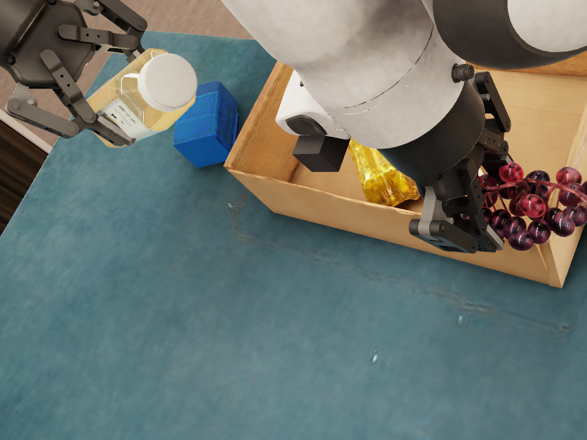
Seen from the camera, pixel 49,210 lies at a depth of 40.4 inches.
Seen from the camera, of pixel 119,360 and pixel 40,172 the further one is pixel 40,172.
Looking through the camera, pixel 98,80 is about 44.3 inches away.
Seen from the camera, pixel 172,179 lies further off than pixel 239,280 by about 5.1 inches.
The camera is separated from pixel 522,188 by 20.4 inches.
Pixel 172,179 lies at a distance from pixel 40,172 of about 11.0 inches.
